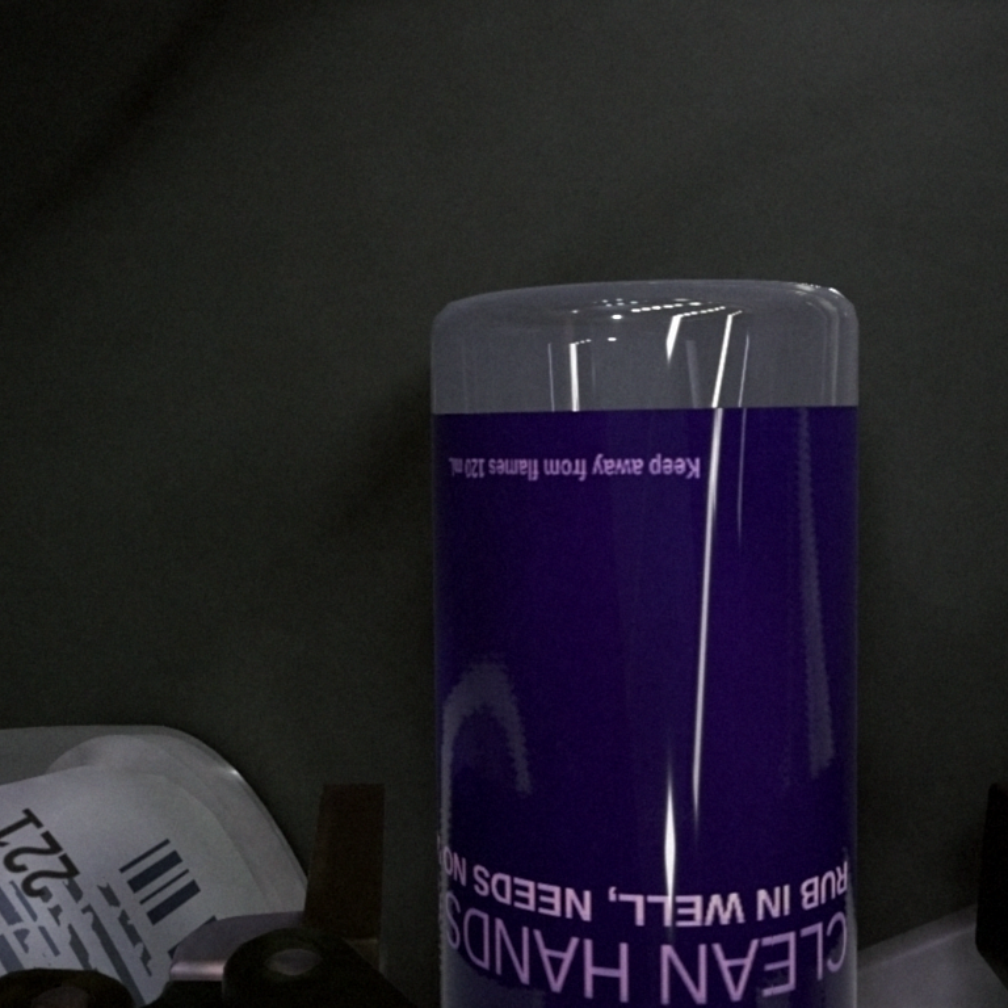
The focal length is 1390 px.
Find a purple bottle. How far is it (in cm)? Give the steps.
Position in the image: (697, 628)
Endpoints: (434, 643), (856, 643)
Span in pixels = 856 − 434 = 422 px
Actual span ≈ 4.5 cm
Distance = focal length × actual span / span in pixels = 1390 × 4.5 / 422 = 14.8 cm
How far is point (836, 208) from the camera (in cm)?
17.1
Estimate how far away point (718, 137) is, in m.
0.176
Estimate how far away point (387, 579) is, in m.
0.200
